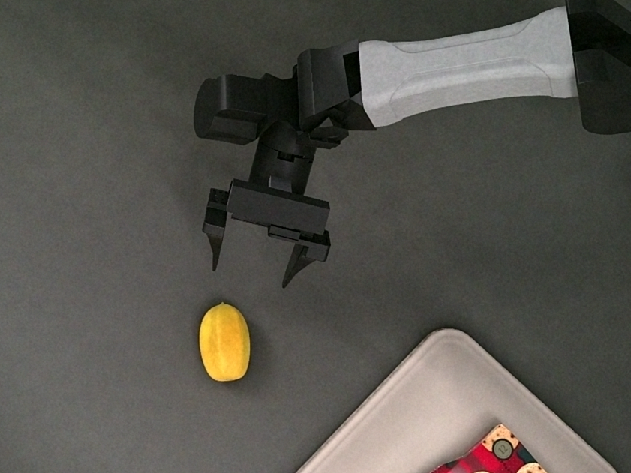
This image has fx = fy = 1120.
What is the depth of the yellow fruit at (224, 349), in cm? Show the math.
Real span ≈ 8.1 cm
Edges: (224, 304), (224, 380)
Apparent span = 380 − 304 = 76 px
Depth = focal length × real span ÷ apparent span = 1120 × 8.1 ÷ 76 = 119.4 cm
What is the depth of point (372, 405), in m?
1.187
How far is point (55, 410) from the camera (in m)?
1.199
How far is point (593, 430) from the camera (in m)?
1.195
